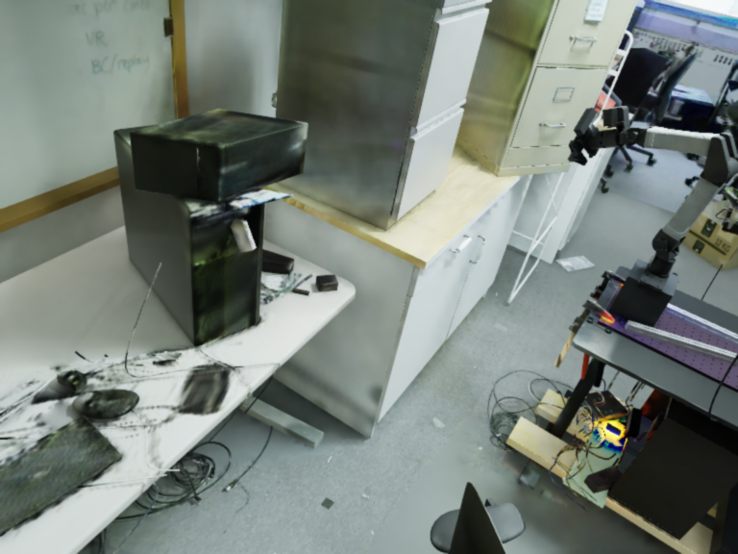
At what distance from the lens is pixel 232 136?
47.54 inches

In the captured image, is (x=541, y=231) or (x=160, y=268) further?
(x=541, y=231)

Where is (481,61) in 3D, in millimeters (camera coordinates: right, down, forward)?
(446, -851, 2161)

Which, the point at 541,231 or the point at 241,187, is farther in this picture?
the point at 541,231

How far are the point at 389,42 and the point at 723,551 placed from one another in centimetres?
192.1

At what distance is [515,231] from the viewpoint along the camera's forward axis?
3.50 metres

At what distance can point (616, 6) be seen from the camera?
75.31 inches

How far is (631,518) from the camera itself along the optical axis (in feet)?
6.45

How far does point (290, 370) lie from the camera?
7.424 ft

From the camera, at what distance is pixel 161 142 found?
1.15 meters

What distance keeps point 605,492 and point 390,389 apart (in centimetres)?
87.2

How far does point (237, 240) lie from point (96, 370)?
46.1cm

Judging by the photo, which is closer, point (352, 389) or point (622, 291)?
point (622, 291)

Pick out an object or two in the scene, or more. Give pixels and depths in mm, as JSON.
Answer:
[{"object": "computer", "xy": [222, 270], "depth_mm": 1346}, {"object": "white counter cabinet", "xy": [413, 350], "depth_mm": 2085}, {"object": "keyboard", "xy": [32, 488], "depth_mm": 1068}, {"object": "black box", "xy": [178, 150], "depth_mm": 1161}, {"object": "mouse", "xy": [111, 398], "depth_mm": 1238}]

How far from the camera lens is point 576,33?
6.264 feet

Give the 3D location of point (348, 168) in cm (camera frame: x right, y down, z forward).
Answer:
(-6.4, -33.4, 168.9)

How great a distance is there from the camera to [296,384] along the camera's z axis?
7.493 ft

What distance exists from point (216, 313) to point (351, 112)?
690 mm
